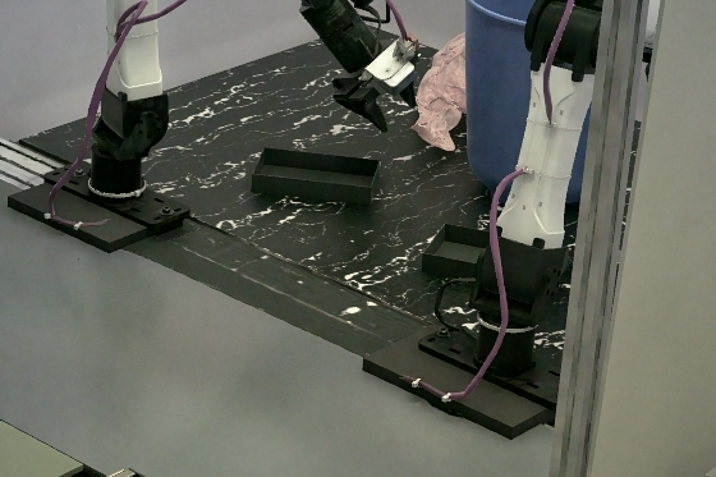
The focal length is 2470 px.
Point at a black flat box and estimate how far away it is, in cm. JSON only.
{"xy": [310, 182], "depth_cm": 314.2}
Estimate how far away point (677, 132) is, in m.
2.275
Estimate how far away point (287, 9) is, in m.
3.699
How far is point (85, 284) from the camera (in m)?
2.888
